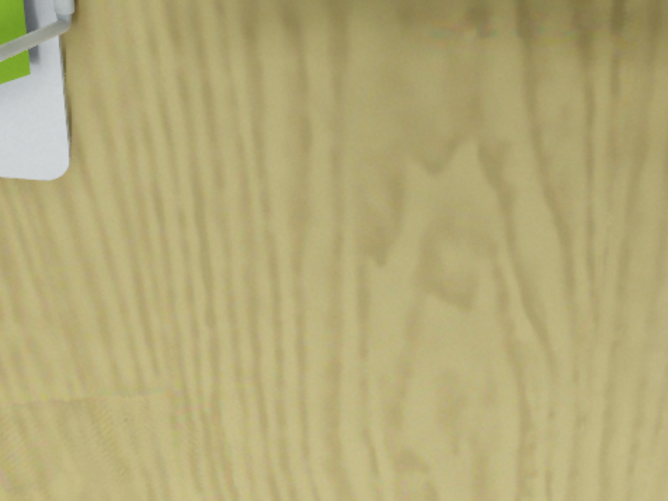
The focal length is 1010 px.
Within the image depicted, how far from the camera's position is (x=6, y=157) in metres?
0.26

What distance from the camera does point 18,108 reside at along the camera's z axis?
247 mm

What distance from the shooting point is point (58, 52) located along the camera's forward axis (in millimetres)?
239

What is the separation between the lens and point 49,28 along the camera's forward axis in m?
0.23

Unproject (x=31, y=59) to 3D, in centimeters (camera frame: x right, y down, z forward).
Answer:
(-7.2, -4.5, 24.0)

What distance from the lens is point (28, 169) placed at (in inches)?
10.10

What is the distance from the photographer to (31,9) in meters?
0.23

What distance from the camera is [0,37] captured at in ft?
0.74

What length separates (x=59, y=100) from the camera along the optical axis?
24.6cm

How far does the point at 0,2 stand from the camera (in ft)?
0.73

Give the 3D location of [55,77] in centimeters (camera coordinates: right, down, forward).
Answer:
(-6.7, -4.1, 24.3)
